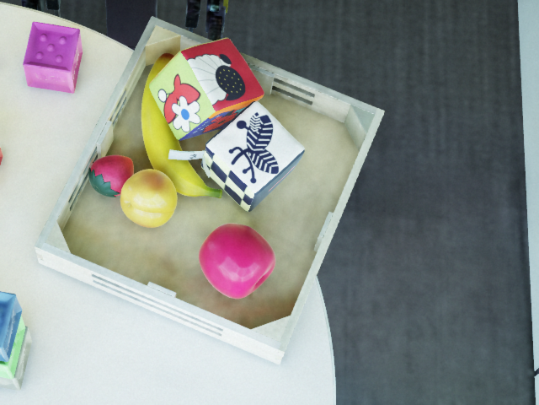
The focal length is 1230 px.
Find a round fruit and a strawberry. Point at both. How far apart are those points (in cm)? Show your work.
Round fruit: at (154, 202), depth ≈ 129.5 cm
Strawberry: at (115, 167), depth ≈ 132.3 cm
Gap in the image plane ≈ 5.8 cm
Depth gap = 132.3 − 129.5 = 2.8 cm
Straight-line distance = √(gap in the image plane² + depth gap²) = √(5.8² + 2.8²) = 6.4 cm
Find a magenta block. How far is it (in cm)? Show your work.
Position in the image: (54, 50)
Edge pixels: (47, 89), (58, 25)
Apparent size = √((58 − 47)² + (89 − 25)²) = 65 px
Actual size ≈ 7.6 cm
Depth = focal length × actual size / apparent size = 1230 × 7.6 / 65 = 143.8 cm
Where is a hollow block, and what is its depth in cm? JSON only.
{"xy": [22, 368], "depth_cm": 126.2}
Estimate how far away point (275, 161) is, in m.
1.299
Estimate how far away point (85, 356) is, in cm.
129.2
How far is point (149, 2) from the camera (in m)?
1.894
